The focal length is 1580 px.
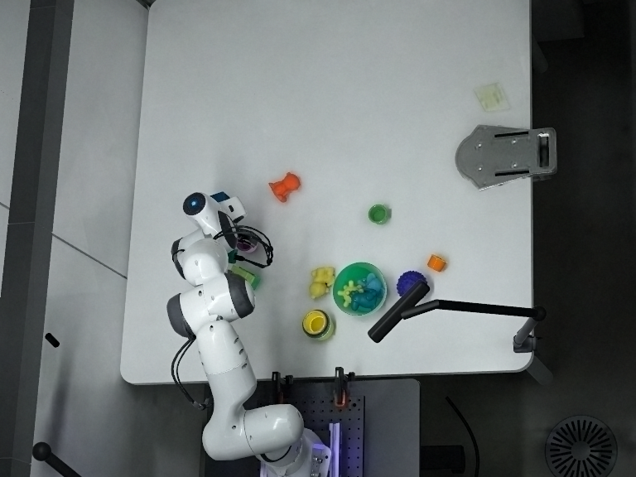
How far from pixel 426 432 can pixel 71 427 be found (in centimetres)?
115.5

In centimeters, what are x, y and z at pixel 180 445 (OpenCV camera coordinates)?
(-43.0, 64.7, 495.5)

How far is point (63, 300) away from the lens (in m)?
4.290

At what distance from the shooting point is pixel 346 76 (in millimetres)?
4608

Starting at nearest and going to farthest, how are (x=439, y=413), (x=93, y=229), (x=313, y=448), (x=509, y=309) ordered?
1. (x=509, y=309)
2. (x=313, y=448)
3. (x=93, y=229)
4. (x=439, y=413)

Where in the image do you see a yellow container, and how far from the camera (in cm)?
[314, 317], 439.0 cm

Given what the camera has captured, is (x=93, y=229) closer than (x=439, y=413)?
Yes

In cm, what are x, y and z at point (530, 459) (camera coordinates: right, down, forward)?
(63.5, 66.0, 472.8)

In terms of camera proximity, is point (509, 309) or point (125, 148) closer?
point (509, 309)

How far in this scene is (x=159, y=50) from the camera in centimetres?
485.1

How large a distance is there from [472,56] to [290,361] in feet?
3.300

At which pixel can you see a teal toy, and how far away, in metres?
[370, 298], 4.282 metres

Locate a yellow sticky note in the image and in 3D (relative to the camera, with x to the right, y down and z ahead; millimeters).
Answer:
(492,94), at (489, -403, 4434)

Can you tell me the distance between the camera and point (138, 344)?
458.4 centimetres

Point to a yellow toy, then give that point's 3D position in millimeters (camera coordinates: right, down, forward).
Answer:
[319, 273], at (3, 98, 4423)

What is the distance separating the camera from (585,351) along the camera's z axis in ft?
15.637

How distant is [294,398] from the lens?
424.6 centimetres

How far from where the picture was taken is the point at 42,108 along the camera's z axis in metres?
2.807

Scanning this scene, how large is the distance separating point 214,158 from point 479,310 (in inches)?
52.08

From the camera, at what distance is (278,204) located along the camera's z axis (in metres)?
4.562

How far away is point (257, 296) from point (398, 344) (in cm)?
45.3

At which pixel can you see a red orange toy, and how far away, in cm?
[279, 192], 452.6 cm
